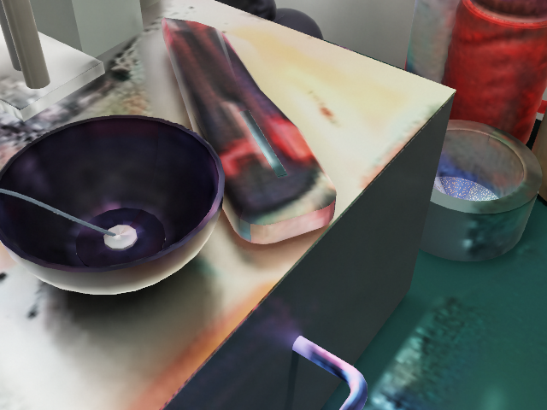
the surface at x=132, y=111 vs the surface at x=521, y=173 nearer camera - the surface at x=132, y=111
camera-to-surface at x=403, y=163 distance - 31.0 centimetres
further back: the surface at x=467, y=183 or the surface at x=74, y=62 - the surface at x=467, y=183
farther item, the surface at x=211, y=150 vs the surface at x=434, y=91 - the surface at x=434, y=91
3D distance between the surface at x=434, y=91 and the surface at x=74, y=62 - 17.5 centimetres
